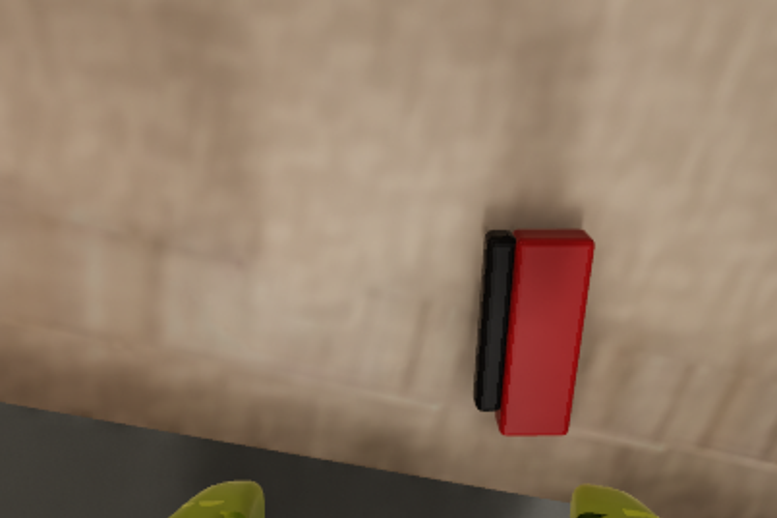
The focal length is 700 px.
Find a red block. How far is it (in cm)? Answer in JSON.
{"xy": [528, 343], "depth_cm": 10.6}
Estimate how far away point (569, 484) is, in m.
0.126
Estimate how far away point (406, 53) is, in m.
0.095
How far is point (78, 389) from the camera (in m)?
0.117
